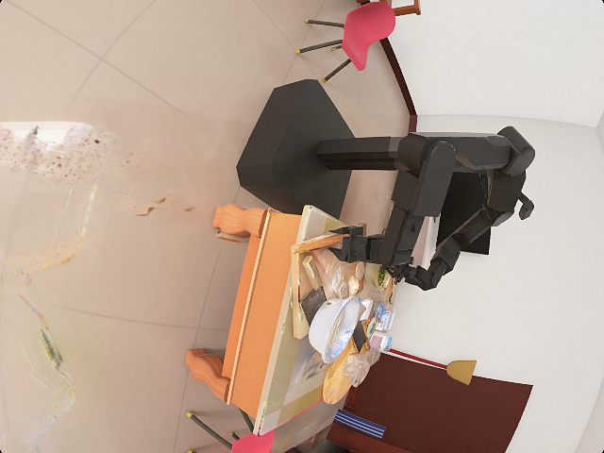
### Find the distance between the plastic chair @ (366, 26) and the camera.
1284 mm

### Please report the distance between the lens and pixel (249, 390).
768 mm

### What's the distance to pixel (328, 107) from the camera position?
1225 mm

